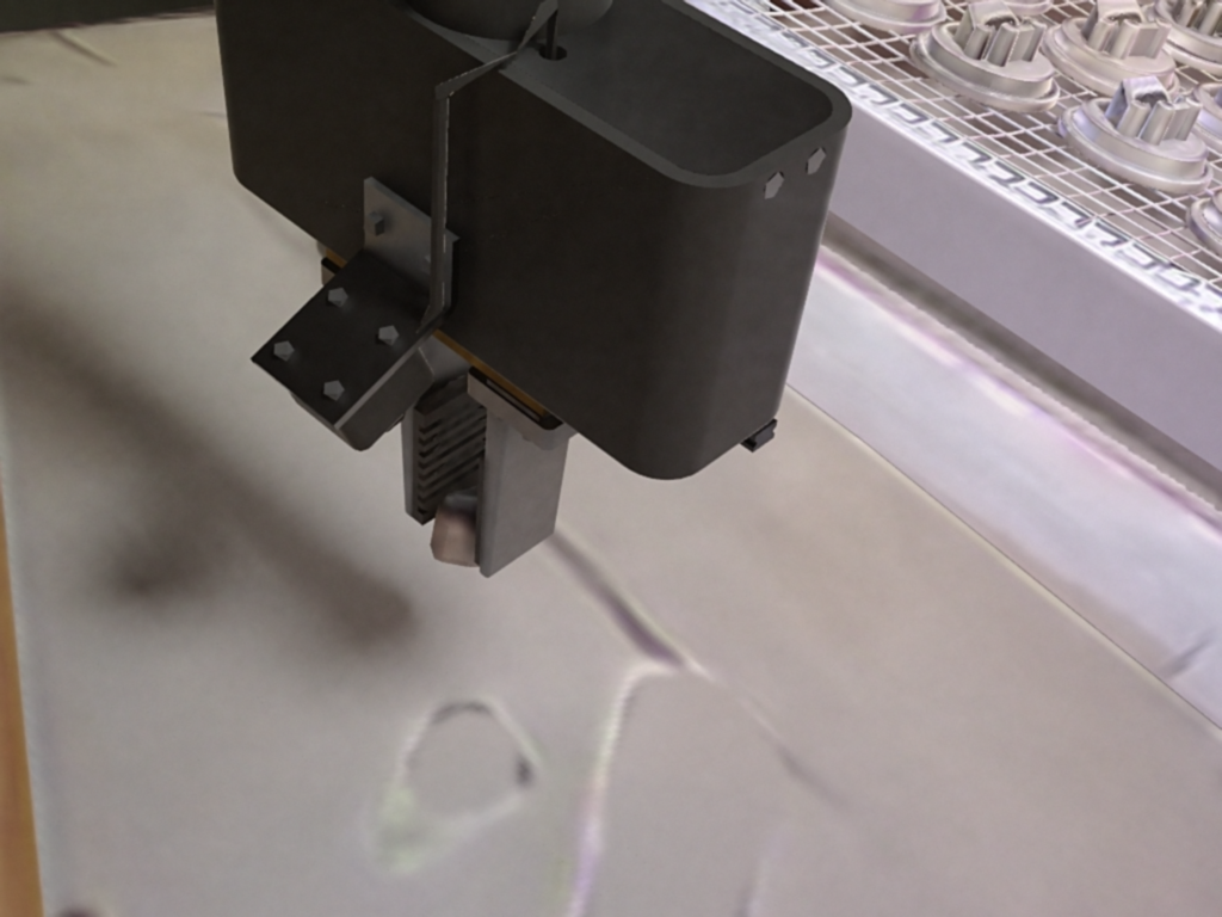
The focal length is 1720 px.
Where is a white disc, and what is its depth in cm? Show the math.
Position in the image: (1136, 122)
Edges: (1084, 98), (1212, 168)
Apparent size = √((1212 − 1084)² + (168 − 98)²) = 146 px
Physical size ≈ 6.1 cm
Depth = focal length × physical size / apparent size = 1720 × 6.1 / 146 = 71.9 cm
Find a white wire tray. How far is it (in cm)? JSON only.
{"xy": [945, 232], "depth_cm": 67.6}
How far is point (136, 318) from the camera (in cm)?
58.4
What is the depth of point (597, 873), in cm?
43.7
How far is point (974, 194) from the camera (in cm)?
66.1
